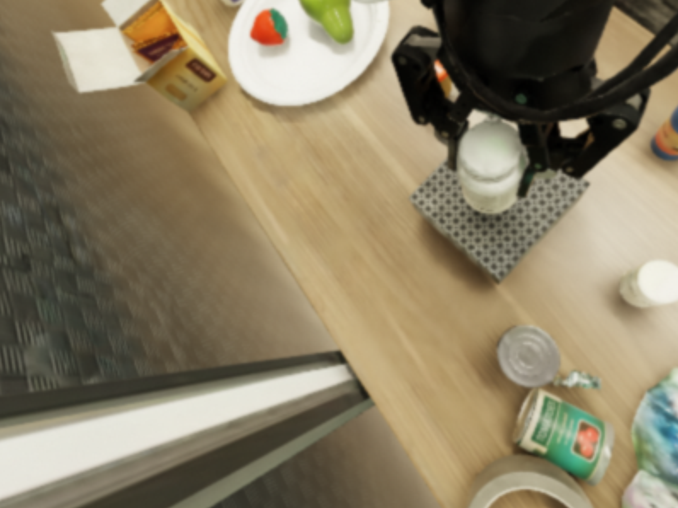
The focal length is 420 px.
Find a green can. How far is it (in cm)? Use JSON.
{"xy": [549, 430], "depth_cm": 32.7}
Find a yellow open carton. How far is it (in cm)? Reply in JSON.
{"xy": [113, 50], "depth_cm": 52.0}
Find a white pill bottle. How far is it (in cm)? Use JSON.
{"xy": [499, 195], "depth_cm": 29.2}
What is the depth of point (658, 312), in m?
0.369
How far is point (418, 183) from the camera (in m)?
0.461
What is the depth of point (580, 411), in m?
0.339
